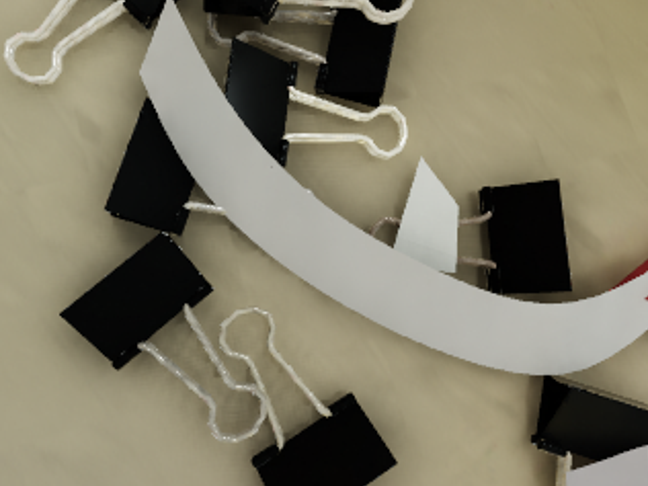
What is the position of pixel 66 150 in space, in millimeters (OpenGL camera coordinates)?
(-58, 21, -97)

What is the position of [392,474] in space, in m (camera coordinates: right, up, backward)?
(0.014, -0.051, -0.098)

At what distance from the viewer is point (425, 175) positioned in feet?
0.343

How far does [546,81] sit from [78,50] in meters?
0.114

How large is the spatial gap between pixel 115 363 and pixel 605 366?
110mm

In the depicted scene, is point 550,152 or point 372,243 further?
point 550,152

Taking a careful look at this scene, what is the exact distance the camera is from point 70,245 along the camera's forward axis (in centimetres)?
9.4

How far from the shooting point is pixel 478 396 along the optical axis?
104 mm

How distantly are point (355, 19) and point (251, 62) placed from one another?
0.027m

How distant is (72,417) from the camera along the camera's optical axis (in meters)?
0.090

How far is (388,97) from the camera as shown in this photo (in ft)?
0.362

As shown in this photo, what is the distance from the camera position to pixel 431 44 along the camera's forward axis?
114mm

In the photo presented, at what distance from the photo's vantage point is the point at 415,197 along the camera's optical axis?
10.3cm

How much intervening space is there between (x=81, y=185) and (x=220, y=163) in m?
0.033

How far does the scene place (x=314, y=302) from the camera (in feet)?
0.330

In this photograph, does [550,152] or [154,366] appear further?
[550,152]
